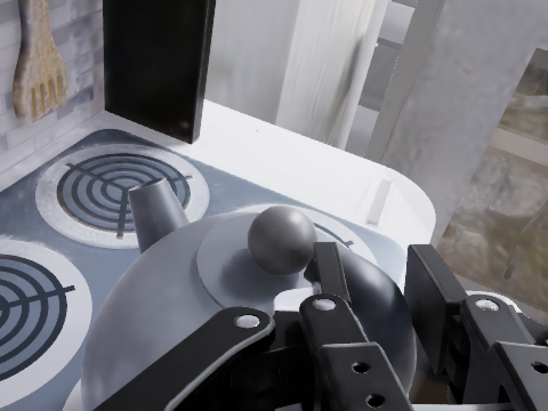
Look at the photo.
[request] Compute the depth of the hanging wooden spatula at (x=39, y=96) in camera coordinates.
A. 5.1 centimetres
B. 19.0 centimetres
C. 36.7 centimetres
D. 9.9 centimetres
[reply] C.
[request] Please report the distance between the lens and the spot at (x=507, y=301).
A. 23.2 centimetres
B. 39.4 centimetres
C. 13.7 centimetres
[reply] C.
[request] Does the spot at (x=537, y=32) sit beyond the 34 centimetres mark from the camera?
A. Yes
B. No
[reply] A.
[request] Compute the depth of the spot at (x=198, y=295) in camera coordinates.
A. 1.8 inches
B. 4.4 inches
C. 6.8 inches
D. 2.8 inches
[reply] C.
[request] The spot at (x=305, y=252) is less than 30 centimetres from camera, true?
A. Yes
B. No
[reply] A.
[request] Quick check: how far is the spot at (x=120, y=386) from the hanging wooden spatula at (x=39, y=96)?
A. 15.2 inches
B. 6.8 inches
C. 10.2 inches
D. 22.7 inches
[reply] C.
